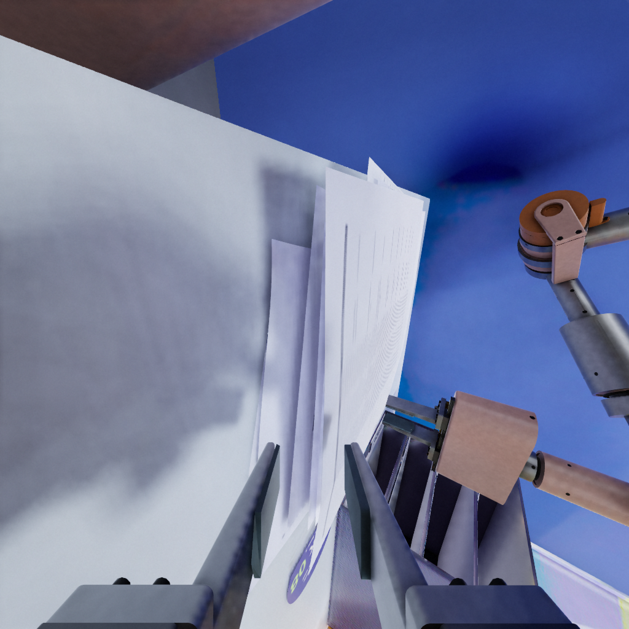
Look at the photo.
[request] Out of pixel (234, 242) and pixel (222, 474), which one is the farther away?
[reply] Pixel (222, 474).
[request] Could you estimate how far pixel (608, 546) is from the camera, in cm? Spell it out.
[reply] Fifty-nine centimetres.
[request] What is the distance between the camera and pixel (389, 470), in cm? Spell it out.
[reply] Sixty-five centimetres.
